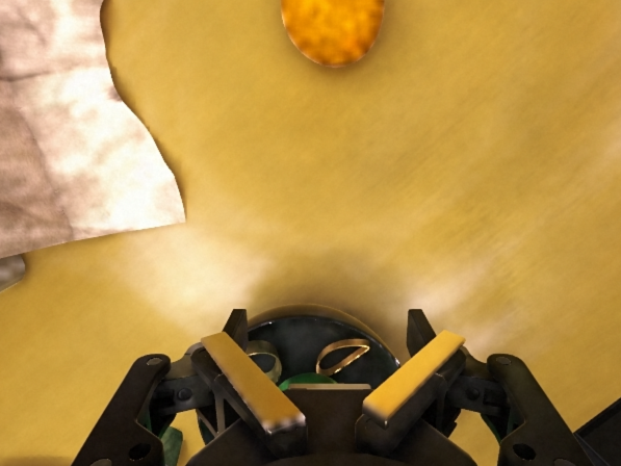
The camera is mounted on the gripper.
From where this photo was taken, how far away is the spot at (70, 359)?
365 mm
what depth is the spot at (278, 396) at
114 mm
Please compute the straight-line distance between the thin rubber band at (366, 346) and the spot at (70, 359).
285 mm
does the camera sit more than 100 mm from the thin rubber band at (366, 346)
yes
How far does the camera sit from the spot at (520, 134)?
297 mm
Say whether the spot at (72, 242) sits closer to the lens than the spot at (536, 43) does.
no
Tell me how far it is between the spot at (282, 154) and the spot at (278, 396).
227 mm
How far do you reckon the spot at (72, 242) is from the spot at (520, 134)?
397 mm
